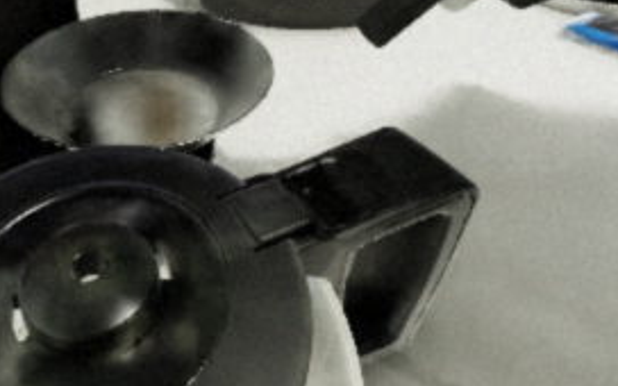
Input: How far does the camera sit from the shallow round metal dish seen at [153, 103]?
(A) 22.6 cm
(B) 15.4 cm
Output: (A) 22.6 cm
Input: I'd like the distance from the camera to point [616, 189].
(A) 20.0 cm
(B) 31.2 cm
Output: (B) 31.2 cm
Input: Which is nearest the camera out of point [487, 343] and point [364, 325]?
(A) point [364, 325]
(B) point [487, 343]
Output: (A) point [364, 325]
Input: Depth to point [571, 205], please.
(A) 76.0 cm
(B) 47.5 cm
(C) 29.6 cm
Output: (C) 29.6 cm
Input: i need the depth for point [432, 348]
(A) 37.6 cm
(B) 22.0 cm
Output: (B) 22.0 cm
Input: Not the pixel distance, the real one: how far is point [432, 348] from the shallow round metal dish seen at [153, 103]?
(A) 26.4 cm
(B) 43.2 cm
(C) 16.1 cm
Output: (C) 16.1 cm
